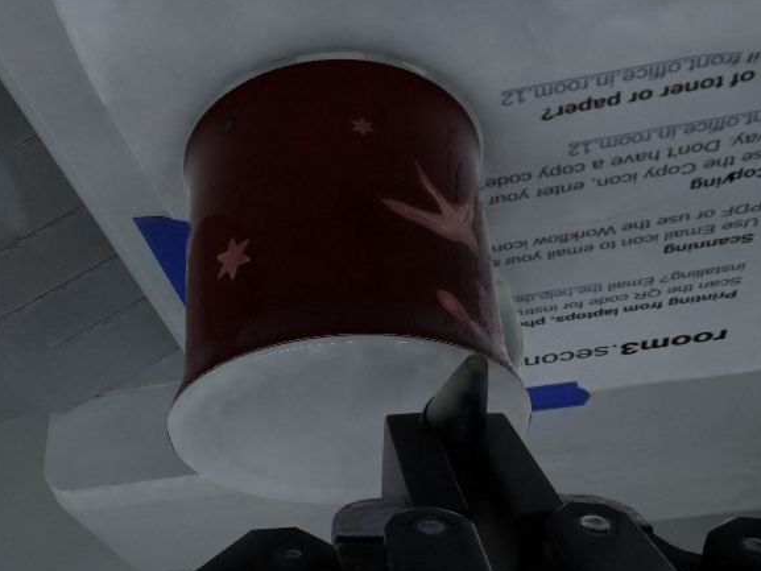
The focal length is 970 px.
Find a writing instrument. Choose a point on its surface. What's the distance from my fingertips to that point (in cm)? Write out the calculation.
Where the fingertips would meet: pixel (440, 463), depth ≈ 17.0 cm
Writing instrument: pixel (464, 420), depth ≈ 15.0 cm
Ahead = object depth - fingertip depth = 15.0 - 17.0 = -2.0 cm
Right of the fingertips ≈ 0.0 cm
Down from the fingertips ≈ -0.9 cm
Straight-line distance = sqrt(ahead^2 + right^2 + down^2) = sqrt((-2.0)^2 + 0.0^2 + (-0.9)^2) = 2.2 cm
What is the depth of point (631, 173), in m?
0.304
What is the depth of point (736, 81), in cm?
27.1
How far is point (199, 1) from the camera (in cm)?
24.5
